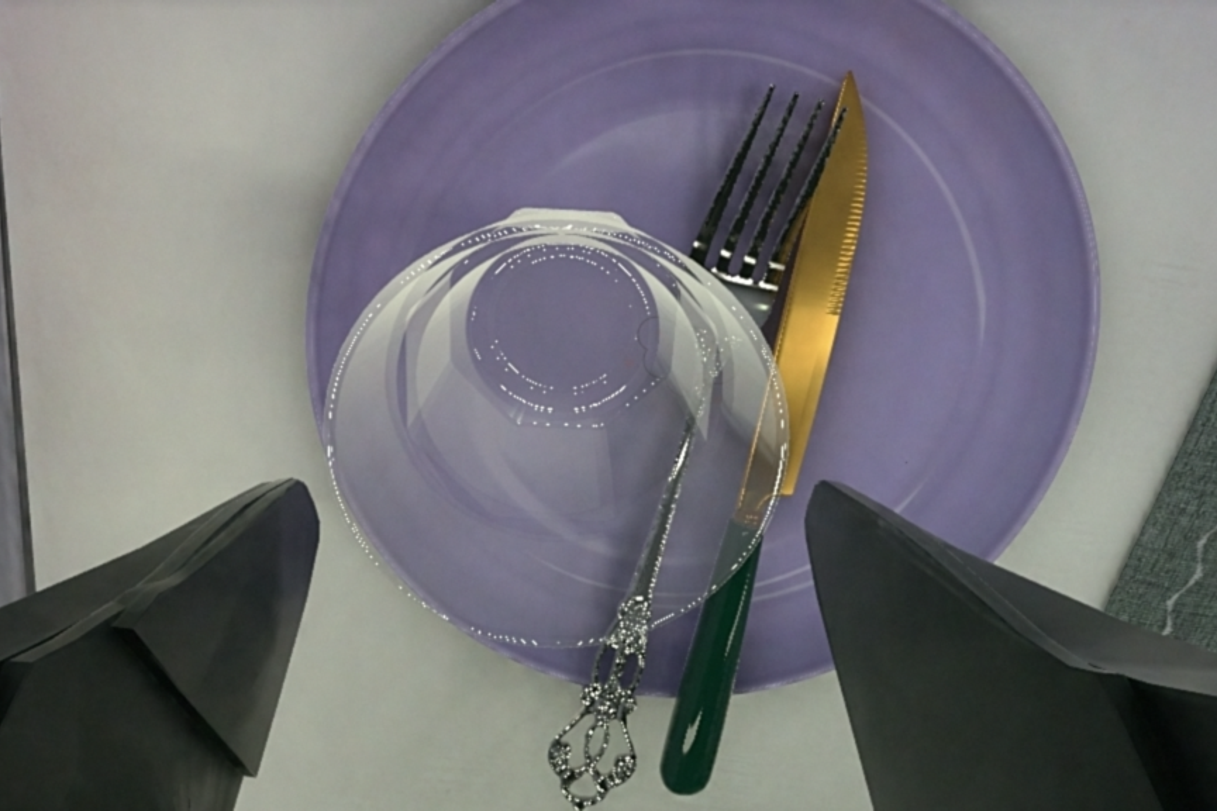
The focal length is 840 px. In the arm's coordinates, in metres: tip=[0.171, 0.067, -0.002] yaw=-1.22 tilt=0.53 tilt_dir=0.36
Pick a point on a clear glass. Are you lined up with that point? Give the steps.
Clear glass: pixel (499, 492)
Spot straight below the gripper: (564, 340)
Offset right in the picture ~ -0.015 m
Offset up in the picture ~ -0.024 m
Picture right, in the arm's axes = (cos(yaw), sin(yaw)) = (cos(-1.22), sin(-1.22)) = (0.344, -0.939)
Picture up, in the arm's axes = (-sin(yaw), cos(yaw)) = (0.939, 0.344)
Move = offset right * picture right + offset up * picture up = -0.015 * (0.344, -0.939) + (-0.024) * (0.939, 0.344) = (-0.028, 0.006) m
Target = tip + move = (0.171, 0.067) + (-0.028, 0.006) = (0.143, 0.073) m
Length of the move = sqrt((-0.028)**2 + 0.006**2) = 0.029 m
Lined up (within 0.02 m)? 0.029 >= 0.02, so no
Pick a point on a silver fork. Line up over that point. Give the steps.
Silver fork: pixel (743, 289)
Spot straight below the gripper: (564, 340)
Offset right in the picture ~ 0.048 m
Offset up in the picture ~ 0.012 m
Picture right, in the arm's axes = (cos(yaw), sin(yaw)) = (cos(-1.22), sin(-1.22)) = (0.344, -0.939)
Picture up, in the arm's axes = (-sin(yaw), cos(yaw)) = (0.939, 0.344)
Move = offset right * picture right + offset up * picture up = 0.048 * (0.344, -0.939) + 0.012 * (0.939, 0.344) = (0.028, -0.041) m
Target = tip + move = (0.171, 0.067) + (0.028, -0.041) = (0.199, 0.026) m
Length of the move = sqrt(0.028**2 + (-0.041)**2) = 0.050 m
Lined up before the move (within 0.02 m)? 0.050 >= 0.02, so no
